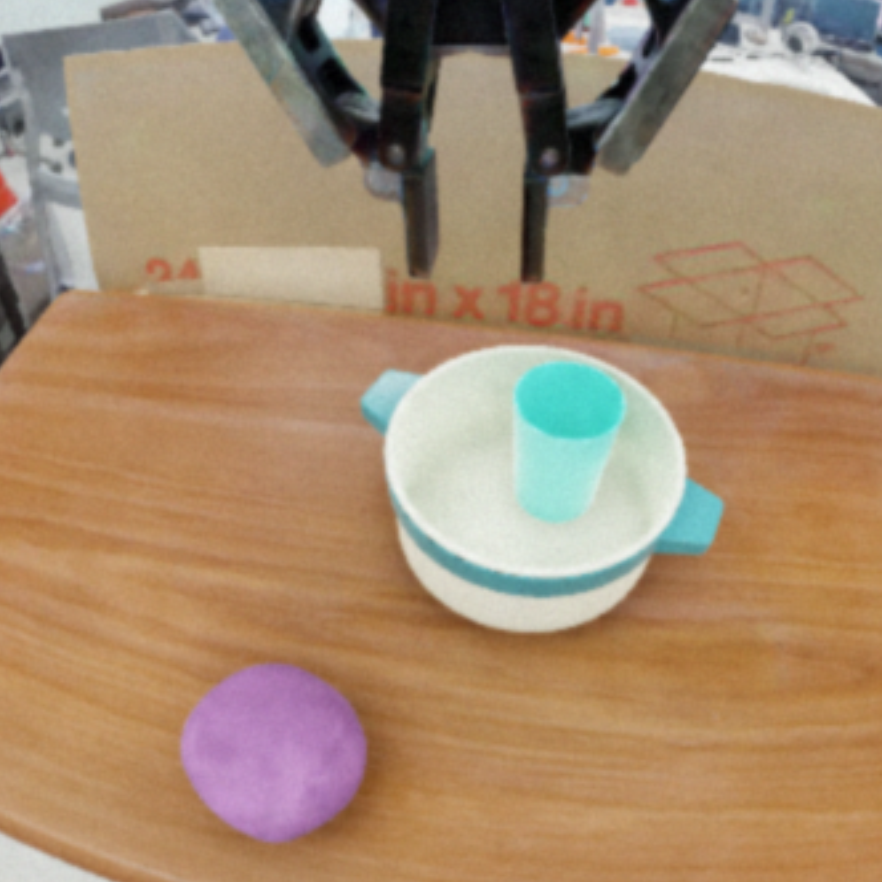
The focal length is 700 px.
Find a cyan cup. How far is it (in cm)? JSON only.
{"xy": [567, 434], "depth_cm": 33.6}
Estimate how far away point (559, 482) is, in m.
0.298
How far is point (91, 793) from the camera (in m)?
0.216
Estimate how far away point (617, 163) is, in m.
0.178
